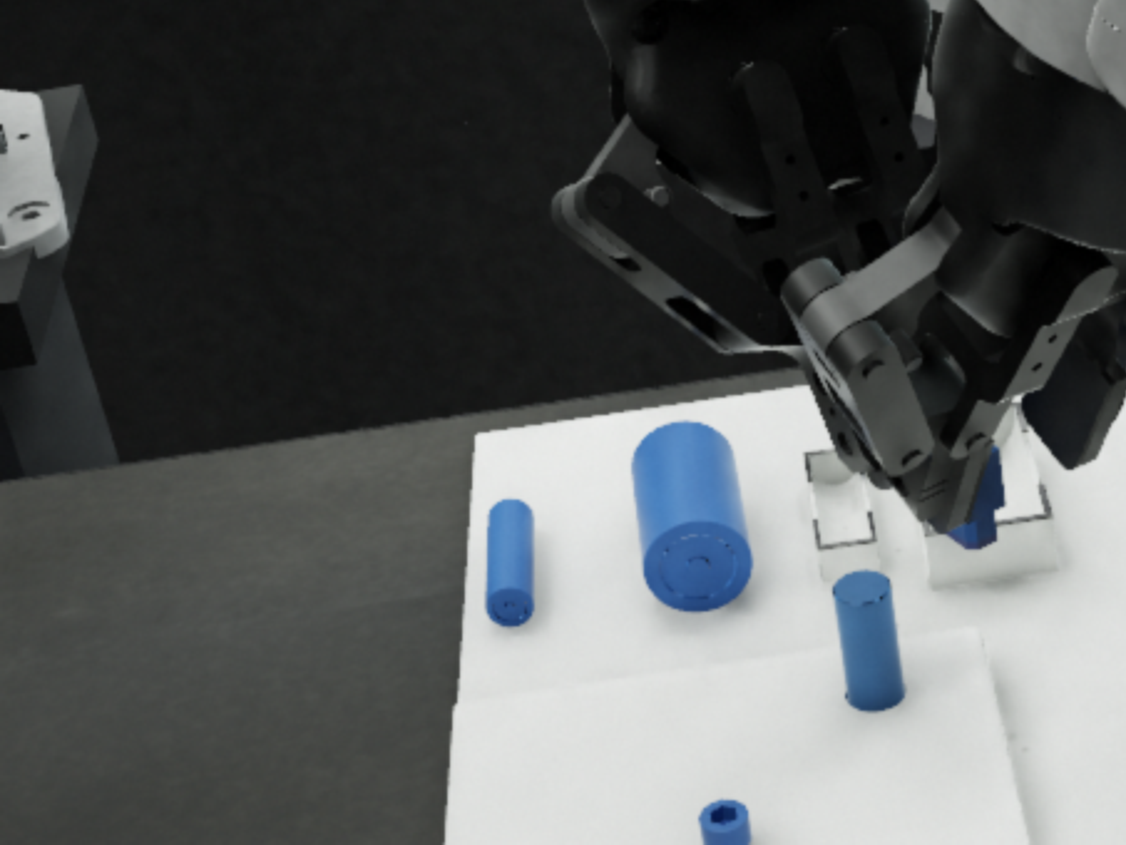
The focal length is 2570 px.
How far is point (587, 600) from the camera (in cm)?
78.8
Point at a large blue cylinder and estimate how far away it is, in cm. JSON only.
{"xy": [709, 525], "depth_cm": 76.0}
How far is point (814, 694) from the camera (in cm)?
71.2
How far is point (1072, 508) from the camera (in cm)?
79.7
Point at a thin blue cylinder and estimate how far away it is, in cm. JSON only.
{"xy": [500, 597], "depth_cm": 77.6}
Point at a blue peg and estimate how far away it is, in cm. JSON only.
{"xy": [878, 659], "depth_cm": 69.4}
